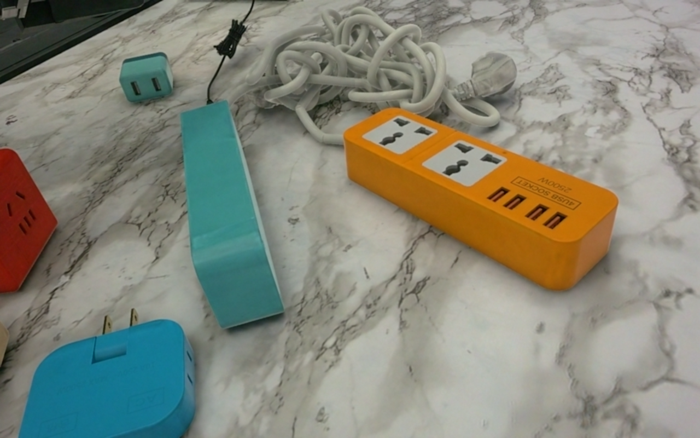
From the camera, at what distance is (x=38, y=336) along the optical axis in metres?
0.267

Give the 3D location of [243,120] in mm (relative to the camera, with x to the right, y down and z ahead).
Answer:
(-86, -80, 427)

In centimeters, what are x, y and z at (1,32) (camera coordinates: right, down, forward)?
(-47.0, -25.2, 70.9)

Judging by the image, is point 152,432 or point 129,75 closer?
point 152,432

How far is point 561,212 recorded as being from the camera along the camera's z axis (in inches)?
9.73

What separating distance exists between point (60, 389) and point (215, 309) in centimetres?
7.0

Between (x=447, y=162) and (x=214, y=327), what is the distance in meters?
0.150

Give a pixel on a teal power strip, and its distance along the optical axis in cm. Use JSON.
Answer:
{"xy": [239, 255], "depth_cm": 22.7}

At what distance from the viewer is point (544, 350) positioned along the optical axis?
0.744 feet

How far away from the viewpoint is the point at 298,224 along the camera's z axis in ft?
1.028

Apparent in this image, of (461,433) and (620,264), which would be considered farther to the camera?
(620,264)

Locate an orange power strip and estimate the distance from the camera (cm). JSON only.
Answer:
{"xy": [548, 226], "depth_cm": 24.3}

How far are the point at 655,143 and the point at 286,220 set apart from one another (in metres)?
0.240

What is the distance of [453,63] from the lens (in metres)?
0.466

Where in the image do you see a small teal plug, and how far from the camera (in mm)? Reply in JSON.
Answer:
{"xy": [135, 84], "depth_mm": 467}

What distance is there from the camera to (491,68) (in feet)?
1.257

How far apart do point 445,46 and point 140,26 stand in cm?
39.4

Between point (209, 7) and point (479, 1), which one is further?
point (209, 7)

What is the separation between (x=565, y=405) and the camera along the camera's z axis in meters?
0.206

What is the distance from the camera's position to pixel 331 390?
0.223 meters

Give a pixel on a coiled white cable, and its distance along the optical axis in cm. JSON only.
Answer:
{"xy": [495, 70], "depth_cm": 37.9}
